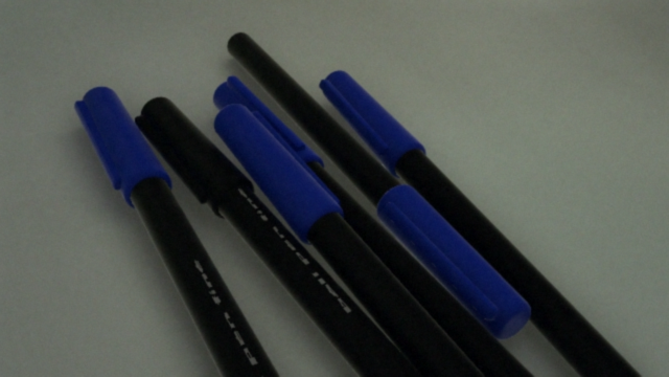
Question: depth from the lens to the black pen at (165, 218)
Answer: Close to 0.151 m.

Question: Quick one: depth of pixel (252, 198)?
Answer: Looks like 0.161 m.

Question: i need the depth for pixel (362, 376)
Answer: I'd estimate 0.130 m.

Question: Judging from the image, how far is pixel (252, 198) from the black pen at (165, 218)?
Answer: That's roughly 0.021 m.

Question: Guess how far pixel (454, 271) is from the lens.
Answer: It's 0.148 m away.

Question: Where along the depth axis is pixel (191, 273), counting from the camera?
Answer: Somewhere near 0.139 m.

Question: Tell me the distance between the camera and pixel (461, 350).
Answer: Roughly 0.135 m from the viewpoint.

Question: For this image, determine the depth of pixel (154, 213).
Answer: Close to 0.153 m.

